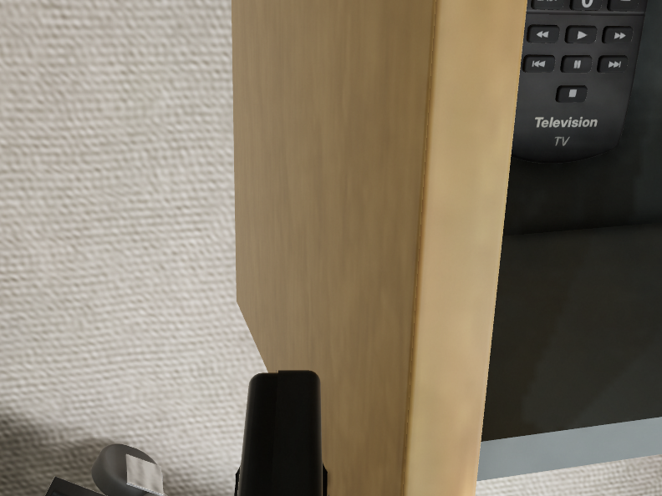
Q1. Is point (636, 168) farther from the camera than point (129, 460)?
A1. No

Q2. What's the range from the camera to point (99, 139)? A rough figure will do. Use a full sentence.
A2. Along the camera's viewing axis, point (99, 139) is 0.64 meters out.

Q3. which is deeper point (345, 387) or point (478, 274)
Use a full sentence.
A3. Comparing point (478, 274) and point (345, 387), the more distant object is point (345, 387).

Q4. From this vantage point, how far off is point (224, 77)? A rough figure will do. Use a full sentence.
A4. The range from the camera to point (224, 77) is 0.65 meters.

